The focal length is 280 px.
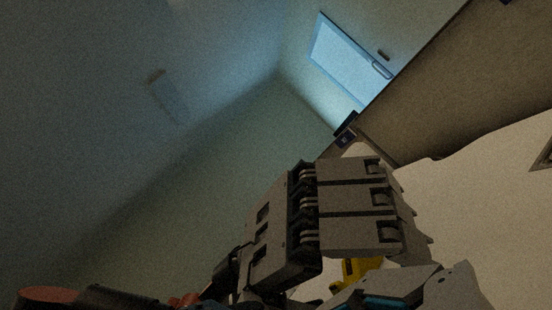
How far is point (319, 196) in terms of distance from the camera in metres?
0.238

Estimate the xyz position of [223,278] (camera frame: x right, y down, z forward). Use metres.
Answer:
(-0.068, 0.167, 0.371)

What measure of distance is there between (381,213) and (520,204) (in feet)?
1.090

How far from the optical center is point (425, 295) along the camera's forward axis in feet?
0.316

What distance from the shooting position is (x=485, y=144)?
0.641m

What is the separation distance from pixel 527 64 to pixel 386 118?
46.3 cm

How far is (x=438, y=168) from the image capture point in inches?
30.11

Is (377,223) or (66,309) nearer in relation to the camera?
(377,223)

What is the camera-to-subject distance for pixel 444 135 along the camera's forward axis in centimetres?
83.3

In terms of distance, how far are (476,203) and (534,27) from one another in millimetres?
328

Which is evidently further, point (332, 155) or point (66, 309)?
point (332, 155)

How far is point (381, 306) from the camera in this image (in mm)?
119

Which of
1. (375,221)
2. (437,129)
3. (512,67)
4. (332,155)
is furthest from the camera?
(332,155)

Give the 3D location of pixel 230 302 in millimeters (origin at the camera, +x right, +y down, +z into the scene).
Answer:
(-46, 154, 288)

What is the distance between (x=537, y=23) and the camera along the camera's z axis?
478 mm

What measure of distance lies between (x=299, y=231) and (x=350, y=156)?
3.127 feet

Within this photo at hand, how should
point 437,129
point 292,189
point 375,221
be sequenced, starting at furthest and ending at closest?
1. point 437,129
2. point 292,189
3. point 375,221

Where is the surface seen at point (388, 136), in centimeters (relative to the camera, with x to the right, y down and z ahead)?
(43.4, -6.6, 105.5)

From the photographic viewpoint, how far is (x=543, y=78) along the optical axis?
1.735ft

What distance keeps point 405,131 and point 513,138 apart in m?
0.403

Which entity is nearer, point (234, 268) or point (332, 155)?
point (234, 268)

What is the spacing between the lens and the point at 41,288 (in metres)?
0.633

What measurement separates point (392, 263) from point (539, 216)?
28.8 cm
